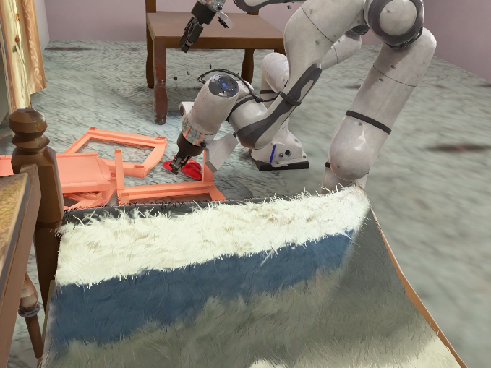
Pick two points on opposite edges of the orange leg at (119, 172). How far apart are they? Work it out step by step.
Actual size ≈ 13.3 cm
Edges: (118, 149), (120, 188)
Size in the image = √((120 − 118)² + (188 − 149)²) = 39 px
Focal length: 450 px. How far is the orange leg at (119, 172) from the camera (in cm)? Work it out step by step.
Depth = focal length × actual size / size in the image = 450 × 13.3 / 39 = 153.5 cm
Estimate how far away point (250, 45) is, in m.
1.93
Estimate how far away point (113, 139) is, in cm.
184.9
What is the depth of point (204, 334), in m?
0.53
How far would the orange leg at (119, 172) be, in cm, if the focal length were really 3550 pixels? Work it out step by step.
Depth = focal length × actual size / size in the image = 3550 × 13.3 / 39 = 1210.6 cm
